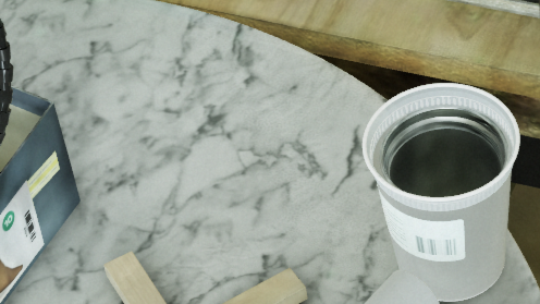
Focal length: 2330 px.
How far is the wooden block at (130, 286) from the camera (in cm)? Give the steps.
Real span ≈ 2.7 cm
Opposite edges: (118, 294), (148, 275)
Span in pixels = sqrt((148 - 118)^2 + (294 - 275)^2) = 36 px
Depth = focal length * real span / span in pixels = 2330 * 2.7 / 36 = 174.8 cm
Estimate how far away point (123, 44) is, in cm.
202.3
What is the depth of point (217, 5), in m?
2.088
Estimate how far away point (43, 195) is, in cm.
183.4
